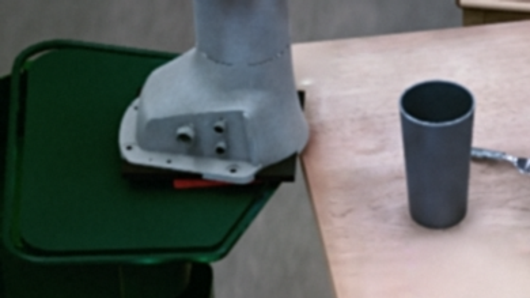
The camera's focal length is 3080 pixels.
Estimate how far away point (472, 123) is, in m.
3.457
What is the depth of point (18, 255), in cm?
352.4
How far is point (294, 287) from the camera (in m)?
4.625
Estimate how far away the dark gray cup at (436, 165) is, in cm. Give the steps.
Physical span ≈ 17.4 cm
Edges: (436, 78), (436, 229)
Apparent span = 229 - 78 = 151 px
Depth = focal length * physical span / apparent span = 3080 * 17.4 / 151 = 354.9 cm
